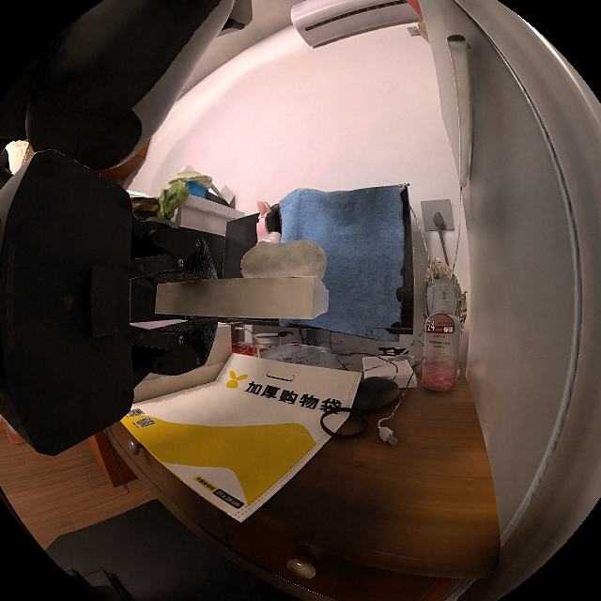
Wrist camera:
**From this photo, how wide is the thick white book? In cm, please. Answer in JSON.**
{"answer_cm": 2.5}

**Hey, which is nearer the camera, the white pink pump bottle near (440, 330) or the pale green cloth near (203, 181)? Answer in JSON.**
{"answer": "white pink pump bottle"}

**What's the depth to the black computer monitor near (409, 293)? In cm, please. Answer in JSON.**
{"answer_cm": 49.5}

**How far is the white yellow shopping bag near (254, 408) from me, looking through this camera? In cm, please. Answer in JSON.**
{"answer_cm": 33.6}

